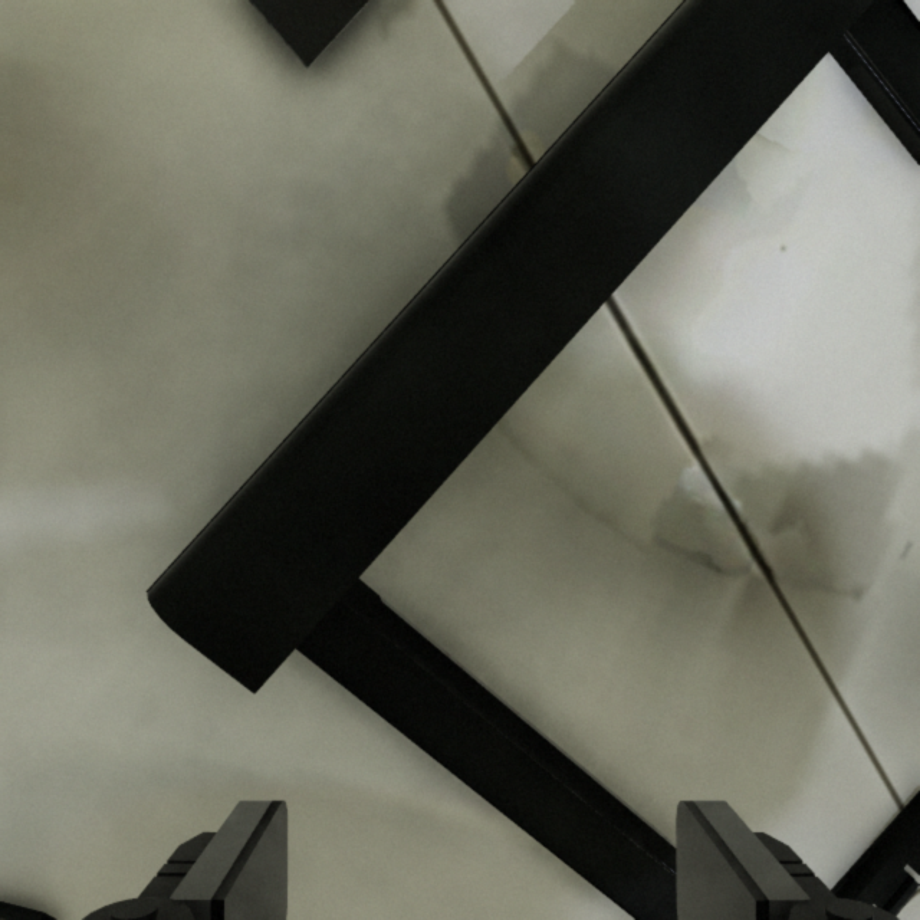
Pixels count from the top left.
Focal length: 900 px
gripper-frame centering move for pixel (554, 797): 2.6 centimeters right, 3.7 centimeters down
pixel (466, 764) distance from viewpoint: 27.0 centimeters
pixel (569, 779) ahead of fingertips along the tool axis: 13.8 centimeters
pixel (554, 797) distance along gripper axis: 13.8 centimeters
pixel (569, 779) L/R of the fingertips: right
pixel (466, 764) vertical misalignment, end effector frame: 2.4 centimeters down
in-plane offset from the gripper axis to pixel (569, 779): 3.1 centimeters right, 3.1 centimeters down
